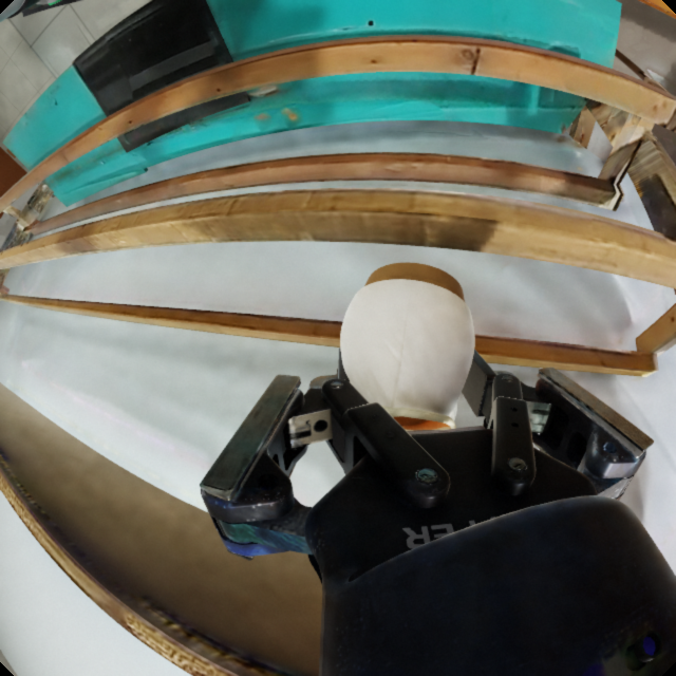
In this image, the depth of the wooden rack near (599, 235) is roughly 12.6 cm.
Measured from the camera, the spot at (334, 297) is 43.9 cm away.
Of the spot at (295, 657) and the spot at (243, 415), the more distant from the viewpoint is the spot at (243, 415).
The distance between the camera and the spot at (321, 363) comes out to 40.7 cm.
The spot at (181, 337) is at a depth of 48.9 cm.
The distance from the camera to the spot at (135, 123) is 34.4 cm.
The spot at (542, 180) has a depth from the camera of 33.6 cm.
